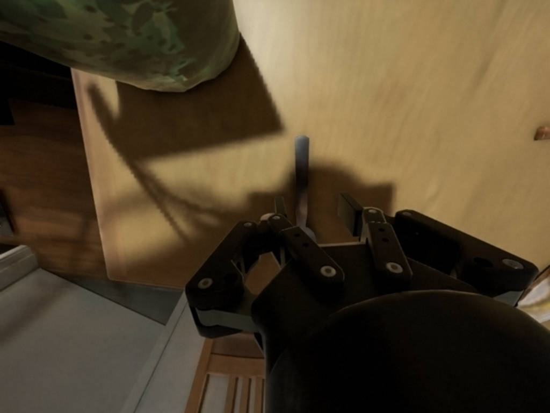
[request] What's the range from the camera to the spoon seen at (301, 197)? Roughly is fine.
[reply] About 19 cm from the camera.
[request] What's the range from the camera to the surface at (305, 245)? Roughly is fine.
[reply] About 9 cm from the camera.
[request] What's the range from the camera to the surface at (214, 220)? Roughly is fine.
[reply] About 21 cm from the camera.
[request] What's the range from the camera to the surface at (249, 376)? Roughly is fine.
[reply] About 67 cm from the camera.
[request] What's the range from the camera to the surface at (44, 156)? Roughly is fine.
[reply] About 89 cm from the camera.
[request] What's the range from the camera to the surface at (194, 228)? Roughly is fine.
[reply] About 22 cm from the camera.
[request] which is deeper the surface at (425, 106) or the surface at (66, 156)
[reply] The surface at (66, 156), I'd say.
